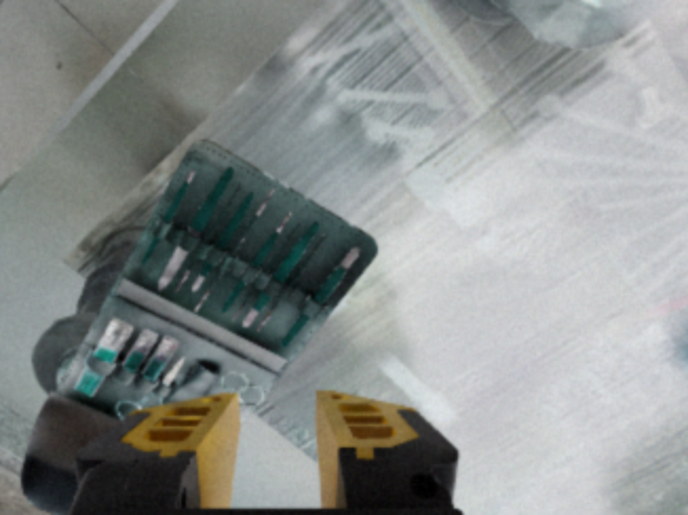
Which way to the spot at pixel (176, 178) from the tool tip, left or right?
Left.

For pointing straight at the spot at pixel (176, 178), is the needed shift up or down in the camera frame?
Up.

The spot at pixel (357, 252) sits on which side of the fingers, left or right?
Right.

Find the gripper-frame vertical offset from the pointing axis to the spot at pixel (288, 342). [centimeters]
Down by 7.5 cm.

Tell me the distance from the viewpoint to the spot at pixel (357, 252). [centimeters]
34.7 cm.

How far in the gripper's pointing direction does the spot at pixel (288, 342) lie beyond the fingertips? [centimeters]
18.5 cm.

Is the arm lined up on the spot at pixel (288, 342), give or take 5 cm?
No.

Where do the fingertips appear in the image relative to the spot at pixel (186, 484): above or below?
Above.

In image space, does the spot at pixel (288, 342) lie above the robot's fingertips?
Yes.

